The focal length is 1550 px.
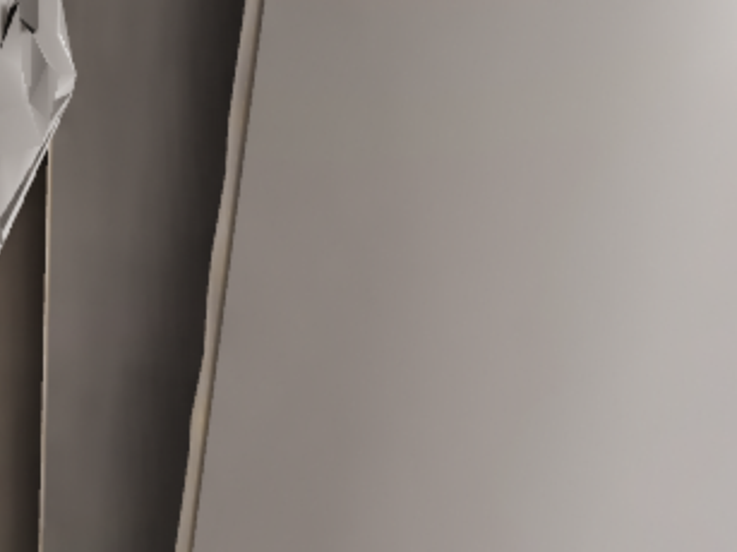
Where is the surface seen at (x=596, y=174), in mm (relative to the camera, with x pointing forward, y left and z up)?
(141, -21, 9)

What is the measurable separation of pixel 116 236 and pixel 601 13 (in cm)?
5.2

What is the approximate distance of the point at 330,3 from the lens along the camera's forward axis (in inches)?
4.86

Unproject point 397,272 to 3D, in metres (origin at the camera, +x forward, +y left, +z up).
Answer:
(0.137, -0.003, 0.000)

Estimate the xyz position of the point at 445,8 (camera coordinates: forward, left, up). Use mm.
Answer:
(126, -6, 22)

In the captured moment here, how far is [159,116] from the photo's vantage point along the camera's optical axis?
149 mm

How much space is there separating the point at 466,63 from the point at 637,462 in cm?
5.6

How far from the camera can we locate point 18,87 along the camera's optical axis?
3.25 inches

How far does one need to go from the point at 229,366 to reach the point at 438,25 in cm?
3.5

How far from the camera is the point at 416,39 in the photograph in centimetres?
12.7

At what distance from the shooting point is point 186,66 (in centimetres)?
14.8

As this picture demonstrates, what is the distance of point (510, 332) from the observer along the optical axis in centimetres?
14.5

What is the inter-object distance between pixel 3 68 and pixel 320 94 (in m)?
0.049

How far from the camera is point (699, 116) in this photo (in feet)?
0.478

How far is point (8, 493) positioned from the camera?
176mm

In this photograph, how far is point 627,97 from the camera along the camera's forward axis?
13.9 cm

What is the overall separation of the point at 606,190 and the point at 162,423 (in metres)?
0.055
